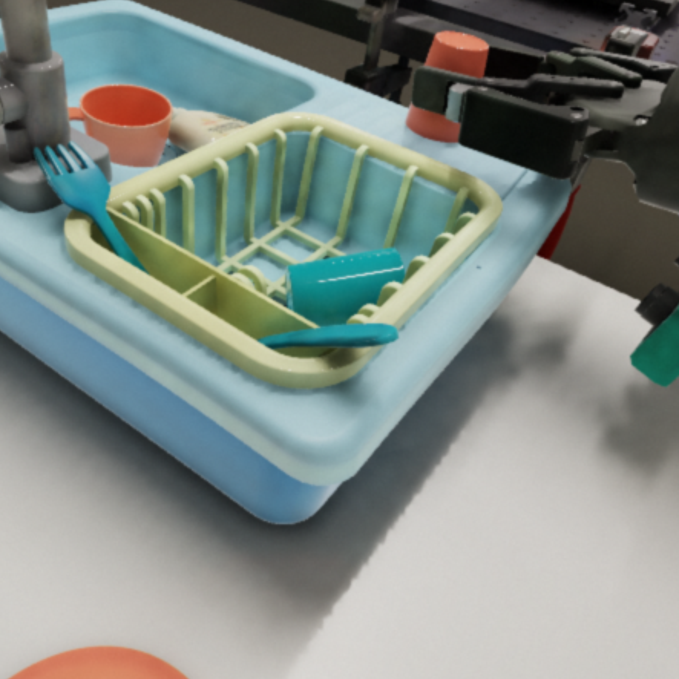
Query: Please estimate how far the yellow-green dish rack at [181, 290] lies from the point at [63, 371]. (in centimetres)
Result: 9.5
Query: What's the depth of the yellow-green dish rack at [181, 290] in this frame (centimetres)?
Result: 27.1
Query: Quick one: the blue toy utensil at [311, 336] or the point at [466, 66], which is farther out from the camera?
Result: point at [466, 66]
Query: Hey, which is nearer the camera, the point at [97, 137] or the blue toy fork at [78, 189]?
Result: blue toy fork at [78, 189]
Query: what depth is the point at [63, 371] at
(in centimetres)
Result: 32.2
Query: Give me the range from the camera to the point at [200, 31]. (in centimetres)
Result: 46.0
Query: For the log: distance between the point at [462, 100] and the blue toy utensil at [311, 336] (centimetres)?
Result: 16.4
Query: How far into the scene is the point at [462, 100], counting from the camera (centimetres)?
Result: 31.5
